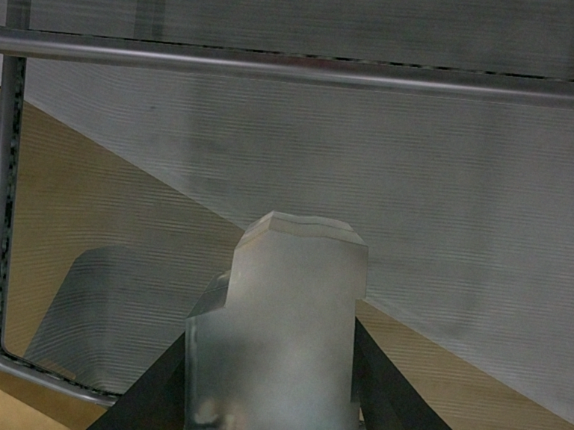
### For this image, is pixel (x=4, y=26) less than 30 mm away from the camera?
No

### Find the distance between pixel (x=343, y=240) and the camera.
71 mm

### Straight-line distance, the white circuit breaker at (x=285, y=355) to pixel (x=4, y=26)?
110 mm

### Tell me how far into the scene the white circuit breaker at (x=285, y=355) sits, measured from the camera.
71 mm

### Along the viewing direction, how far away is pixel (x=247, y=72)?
52 mm

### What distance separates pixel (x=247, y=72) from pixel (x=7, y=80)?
93 mm

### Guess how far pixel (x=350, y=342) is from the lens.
71 mm

